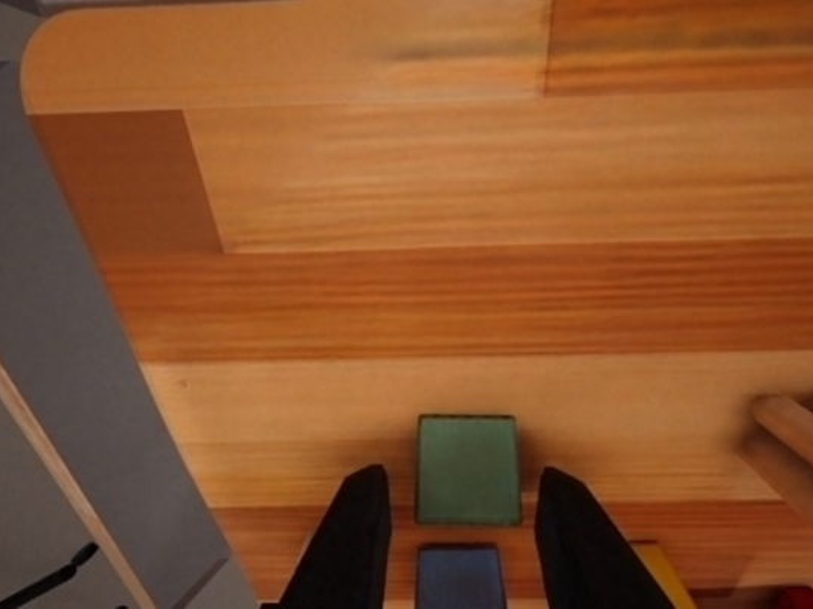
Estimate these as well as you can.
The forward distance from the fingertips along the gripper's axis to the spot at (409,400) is 0.01 m.
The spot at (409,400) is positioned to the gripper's left.
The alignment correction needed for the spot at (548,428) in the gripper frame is 0.03 m right and 0.02 m up.
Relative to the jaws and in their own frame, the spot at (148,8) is 0.06 m left, 0.12 m up and 0.01 m forward.
